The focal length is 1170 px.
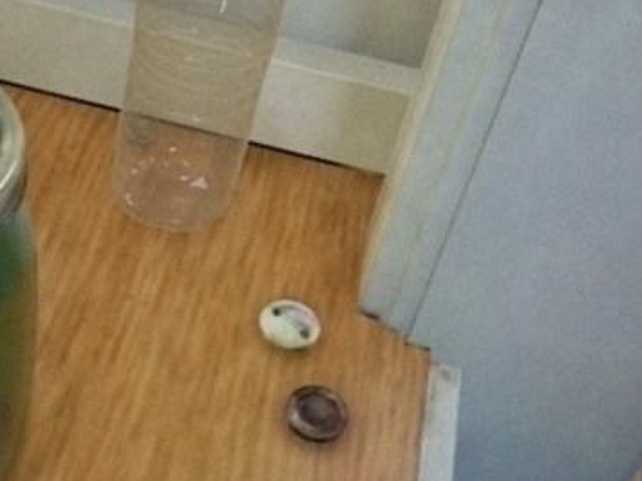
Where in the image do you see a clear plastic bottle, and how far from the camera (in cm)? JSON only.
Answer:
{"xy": [179, 105], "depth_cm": 49.2}

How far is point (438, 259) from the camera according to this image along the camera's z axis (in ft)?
1.663

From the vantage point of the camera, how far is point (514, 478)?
0.608 metres

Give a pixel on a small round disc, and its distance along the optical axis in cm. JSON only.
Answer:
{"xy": [283, 330], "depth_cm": 52.8}

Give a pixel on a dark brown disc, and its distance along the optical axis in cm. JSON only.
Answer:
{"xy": [306, 411], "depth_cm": 50.0}

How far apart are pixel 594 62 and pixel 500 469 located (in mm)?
255

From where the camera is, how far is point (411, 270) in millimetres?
517

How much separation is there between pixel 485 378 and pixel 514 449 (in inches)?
2.20

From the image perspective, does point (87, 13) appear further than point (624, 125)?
Yes

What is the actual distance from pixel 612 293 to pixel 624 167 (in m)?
0.071

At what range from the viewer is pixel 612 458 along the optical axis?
0.584m

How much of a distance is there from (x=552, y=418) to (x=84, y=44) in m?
0.296

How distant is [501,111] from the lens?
447 millimetres

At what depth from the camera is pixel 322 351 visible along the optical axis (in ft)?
1.741

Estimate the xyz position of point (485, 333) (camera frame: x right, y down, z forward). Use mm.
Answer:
(75, 42, 534)

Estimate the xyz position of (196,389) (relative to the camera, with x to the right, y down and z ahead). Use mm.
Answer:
(-54, 64, 502)

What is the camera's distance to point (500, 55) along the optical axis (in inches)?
17.06

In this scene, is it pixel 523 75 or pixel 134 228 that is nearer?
pixel 523 75

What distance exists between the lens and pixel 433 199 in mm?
488

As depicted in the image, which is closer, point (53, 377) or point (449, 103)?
point (449, 103)
